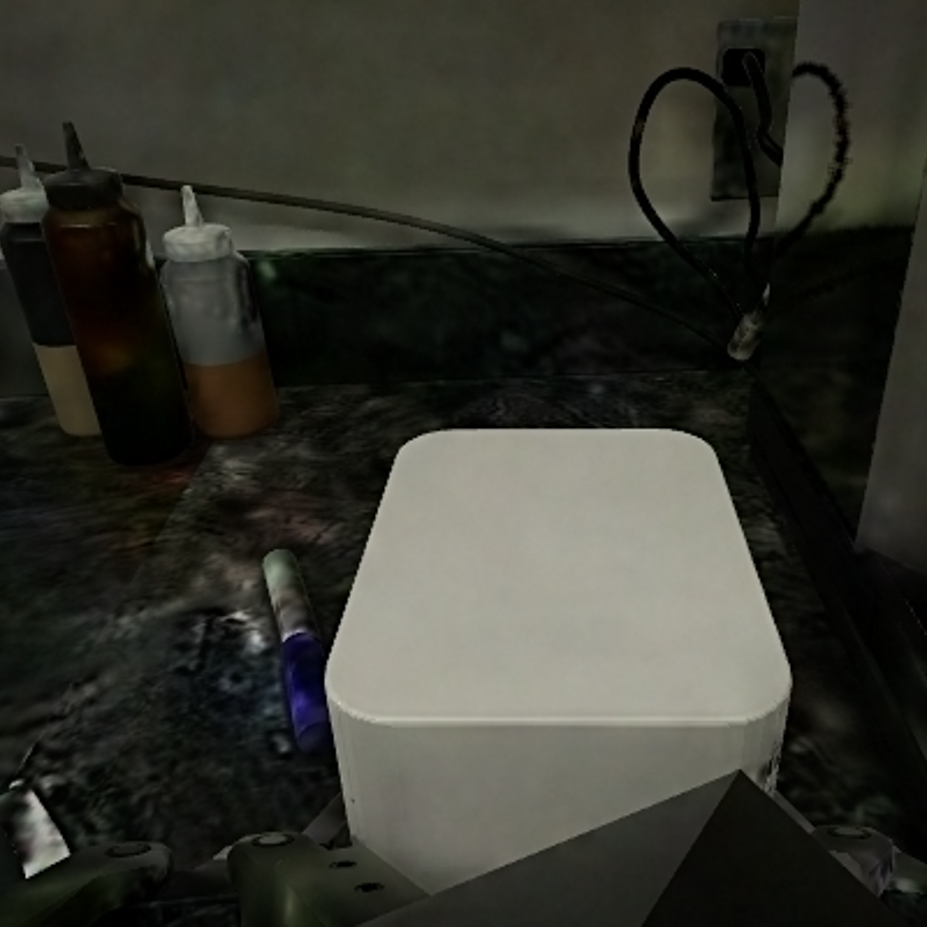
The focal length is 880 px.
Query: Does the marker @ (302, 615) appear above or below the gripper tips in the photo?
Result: above
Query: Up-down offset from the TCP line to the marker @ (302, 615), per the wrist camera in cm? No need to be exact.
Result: up 3
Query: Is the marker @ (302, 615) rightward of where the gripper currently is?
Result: nope
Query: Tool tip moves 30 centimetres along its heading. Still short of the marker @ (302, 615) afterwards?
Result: nope
